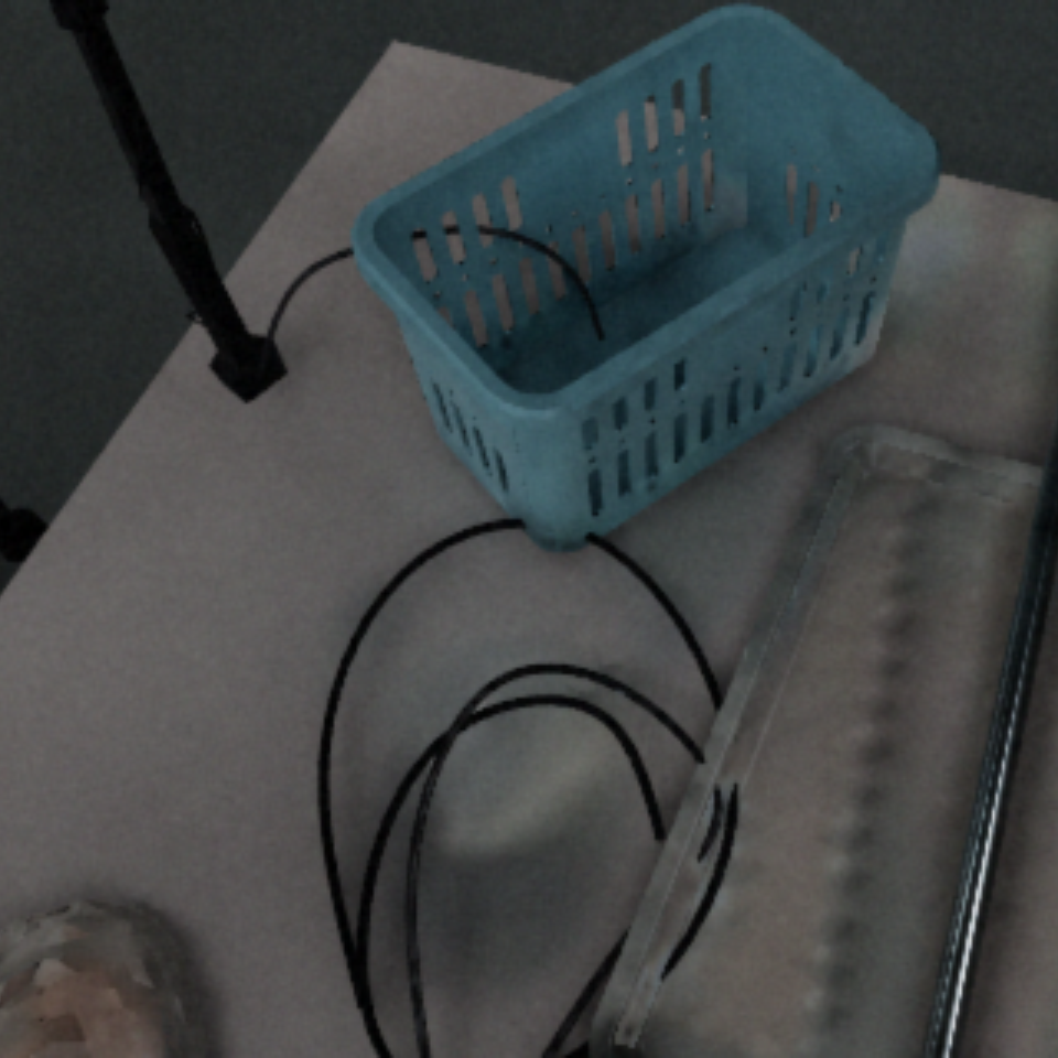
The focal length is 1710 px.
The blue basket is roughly 29.9 centimetres across.
